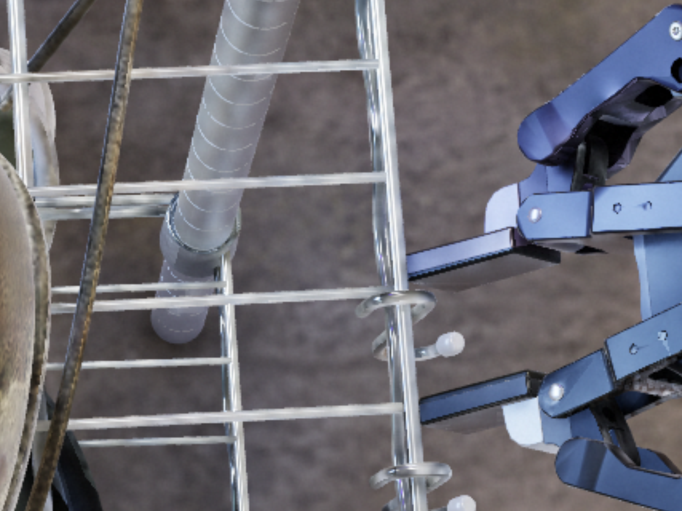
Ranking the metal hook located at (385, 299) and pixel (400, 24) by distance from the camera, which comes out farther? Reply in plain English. Pixel (400, 24) sits farther back.
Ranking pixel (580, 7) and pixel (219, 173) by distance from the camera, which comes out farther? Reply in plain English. Pixel (580, 7) sits farther back.
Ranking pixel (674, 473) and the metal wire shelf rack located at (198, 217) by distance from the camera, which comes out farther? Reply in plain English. The metal wire shelf rack located at (198, 217) sits farther back.
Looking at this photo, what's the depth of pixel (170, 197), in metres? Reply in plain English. 1.32 meters or so.
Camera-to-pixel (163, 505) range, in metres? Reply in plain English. Somewhere near 1.44 meters.
